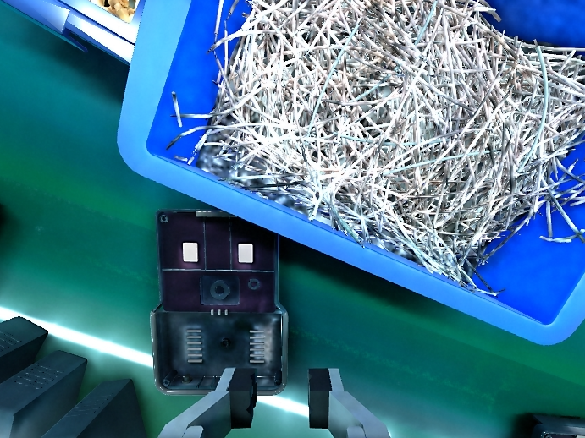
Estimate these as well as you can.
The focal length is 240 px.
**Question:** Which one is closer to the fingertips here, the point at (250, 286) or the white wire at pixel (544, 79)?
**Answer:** The closer one is the point at (250, 286).

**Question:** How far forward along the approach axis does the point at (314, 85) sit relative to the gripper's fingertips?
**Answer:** Roughly 0.04 metres.

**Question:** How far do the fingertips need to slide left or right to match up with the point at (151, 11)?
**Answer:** Around 0.05 metres to the left.

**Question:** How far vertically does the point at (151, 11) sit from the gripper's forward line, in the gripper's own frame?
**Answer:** Looks like 0.17 metres up.

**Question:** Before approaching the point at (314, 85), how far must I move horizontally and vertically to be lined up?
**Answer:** 0.02 metres to the right and 0.15 metres up to line up with the point at (314, 85).

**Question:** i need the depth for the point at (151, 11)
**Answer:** Estimated at 0.10 metres.

